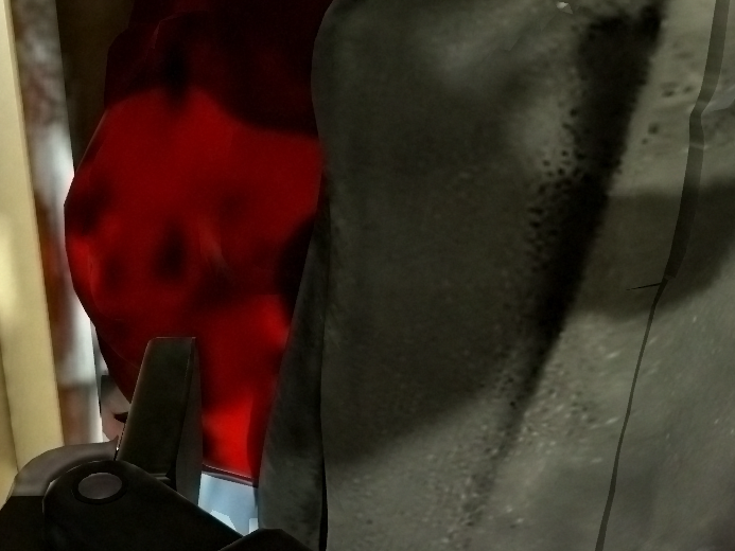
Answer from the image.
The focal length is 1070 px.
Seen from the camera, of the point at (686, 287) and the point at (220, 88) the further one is the point at (220, 88).
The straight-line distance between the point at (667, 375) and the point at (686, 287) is 2.4 centimeters.
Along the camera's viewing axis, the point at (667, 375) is 25.8 centimeters out.
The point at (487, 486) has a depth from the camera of 25.7 centimeters.
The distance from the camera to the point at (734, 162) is 23.4 centimeters.
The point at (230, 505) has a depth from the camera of 34.8 centimeters.
